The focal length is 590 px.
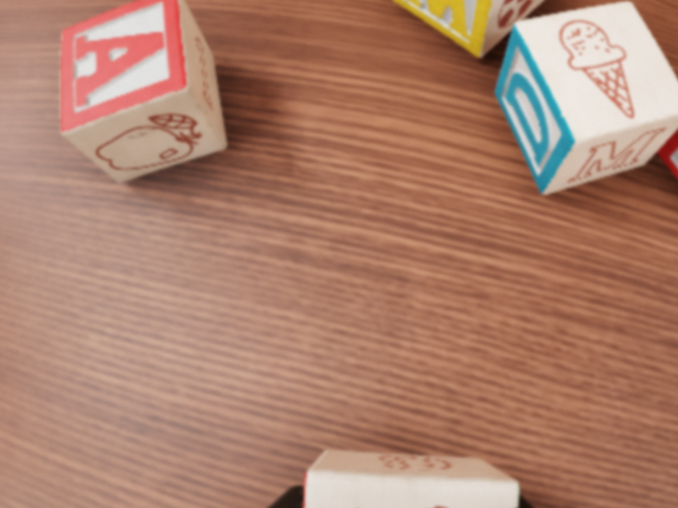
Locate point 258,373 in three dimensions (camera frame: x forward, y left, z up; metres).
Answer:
(0.128, 0.018, -0.026)

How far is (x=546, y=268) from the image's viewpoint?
0.419 ft

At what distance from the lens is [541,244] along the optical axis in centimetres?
12.9

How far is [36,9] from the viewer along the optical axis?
16.7cm

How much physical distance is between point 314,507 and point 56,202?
0.114 metres

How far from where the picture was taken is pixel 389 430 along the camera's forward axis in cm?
12.2

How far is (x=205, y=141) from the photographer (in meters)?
0.135

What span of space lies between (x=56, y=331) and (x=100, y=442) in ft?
0.100

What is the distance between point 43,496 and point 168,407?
0.142ft

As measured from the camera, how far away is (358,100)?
0.144 metres

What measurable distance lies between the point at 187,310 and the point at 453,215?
0.065 meters

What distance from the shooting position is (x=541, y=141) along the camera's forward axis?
0.120m

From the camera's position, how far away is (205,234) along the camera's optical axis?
13.8 cm

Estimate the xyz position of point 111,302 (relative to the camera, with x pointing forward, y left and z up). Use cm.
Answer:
(13.7, 5.6, -1.1)

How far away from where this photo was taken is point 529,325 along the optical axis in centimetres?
12.5

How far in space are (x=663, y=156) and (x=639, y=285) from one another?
3.3cm

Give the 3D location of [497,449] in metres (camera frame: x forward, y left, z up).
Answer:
(0.118, -0.034, -0.042)
